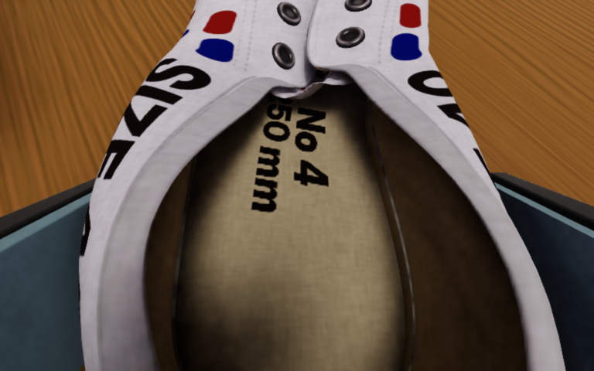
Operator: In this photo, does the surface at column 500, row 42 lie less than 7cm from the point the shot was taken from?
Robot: No
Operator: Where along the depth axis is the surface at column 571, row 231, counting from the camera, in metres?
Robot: Around 0.044m
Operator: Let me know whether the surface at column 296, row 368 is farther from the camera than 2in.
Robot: Yes
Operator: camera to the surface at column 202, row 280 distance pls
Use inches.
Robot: Around 2.9in
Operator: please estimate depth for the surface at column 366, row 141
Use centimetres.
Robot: Around 9.4cm
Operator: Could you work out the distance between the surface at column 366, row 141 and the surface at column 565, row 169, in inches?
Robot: Around 3.2in
